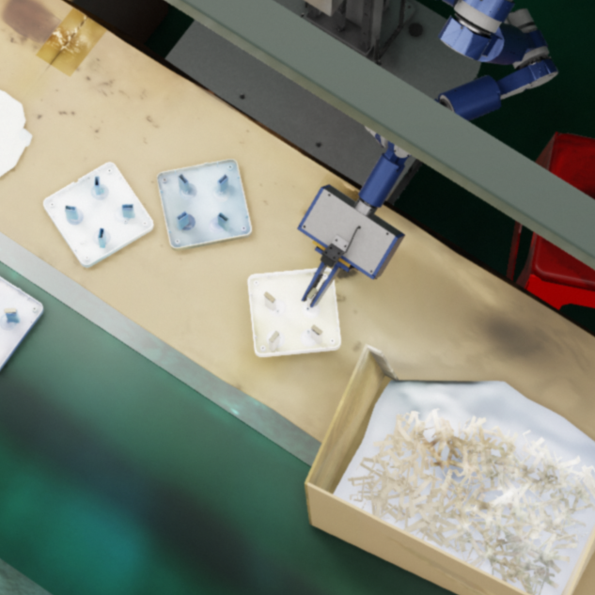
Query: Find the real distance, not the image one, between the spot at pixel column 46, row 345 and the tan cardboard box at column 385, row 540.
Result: ~2 ft
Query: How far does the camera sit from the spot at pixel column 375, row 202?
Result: ~13 ft
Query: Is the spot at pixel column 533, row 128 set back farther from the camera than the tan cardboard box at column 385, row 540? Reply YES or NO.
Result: YES
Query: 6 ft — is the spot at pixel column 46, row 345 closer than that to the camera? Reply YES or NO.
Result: NO
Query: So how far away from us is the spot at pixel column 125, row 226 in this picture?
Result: ~13 ft
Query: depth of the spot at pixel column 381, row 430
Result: ~13 ft
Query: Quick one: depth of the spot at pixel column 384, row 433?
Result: ~13 ft
